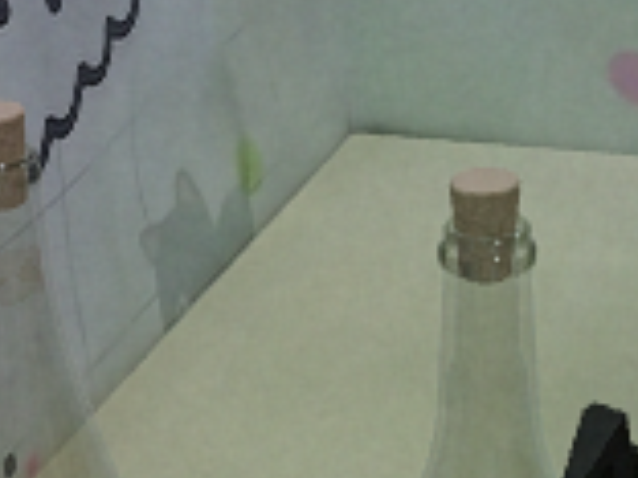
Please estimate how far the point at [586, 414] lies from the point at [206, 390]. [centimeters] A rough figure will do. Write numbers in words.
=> Thirty-seven centimetres
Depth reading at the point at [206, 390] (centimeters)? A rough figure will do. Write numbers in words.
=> One hundred seven centimetres
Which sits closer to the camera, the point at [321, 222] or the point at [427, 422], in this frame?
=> The point at [427, 422]
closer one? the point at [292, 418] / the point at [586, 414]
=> The point at [586, 414]
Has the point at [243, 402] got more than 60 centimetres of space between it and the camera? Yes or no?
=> Yes
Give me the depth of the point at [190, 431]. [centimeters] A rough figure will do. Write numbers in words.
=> One hundred three centimetres
